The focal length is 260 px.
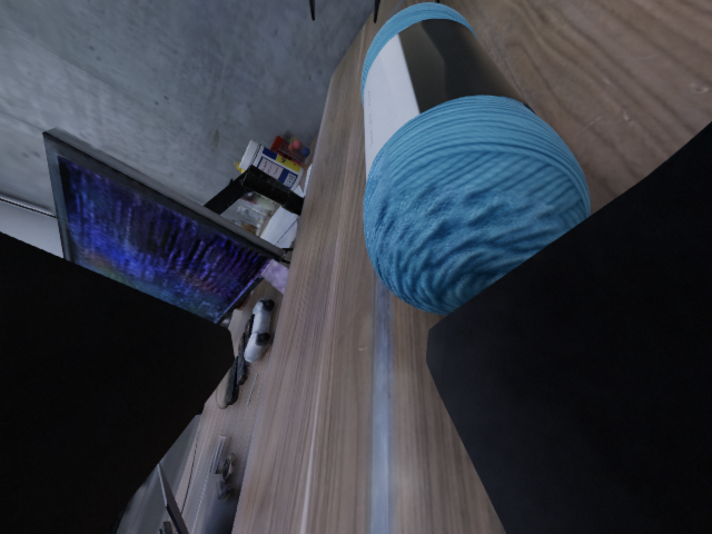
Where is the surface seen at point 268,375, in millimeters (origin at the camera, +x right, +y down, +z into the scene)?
(-135, 168, 400)

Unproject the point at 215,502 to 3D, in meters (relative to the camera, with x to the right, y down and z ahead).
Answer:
(-0.308, 0.515, 0.566)

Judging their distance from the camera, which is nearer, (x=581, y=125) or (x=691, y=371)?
(x=691, y=371)

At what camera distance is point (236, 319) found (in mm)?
1026

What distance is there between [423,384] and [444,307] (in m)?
0.082

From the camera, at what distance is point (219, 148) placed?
1.157 metres

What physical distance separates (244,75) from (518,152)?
3.619 feet

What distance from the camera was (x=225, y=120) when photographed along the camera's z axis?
1.041 meters

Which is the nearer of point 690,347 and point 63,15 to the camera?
point 690,347

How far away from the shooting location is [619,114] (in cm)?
14.4

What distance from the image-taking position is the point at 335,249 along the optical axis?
1.213 ft

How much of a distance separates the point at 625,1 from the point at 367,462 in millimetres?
355

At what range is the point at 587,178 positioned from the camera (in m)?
0.145

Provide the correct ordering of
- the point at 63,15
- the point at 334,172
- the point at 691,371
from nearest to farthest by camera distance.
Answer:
the point at 691,371 < the point at 334,172 < the point at 63,15

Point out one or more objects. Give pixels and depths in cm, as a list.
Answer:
- laptop (177, 525): 33.9 cm
- white game controller (256, 342): 61.4 cm

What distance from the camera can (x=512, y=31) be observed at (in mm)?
237

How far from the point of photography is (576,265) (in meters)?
0.029

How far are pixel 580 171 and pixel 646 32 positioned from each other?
13.1cm
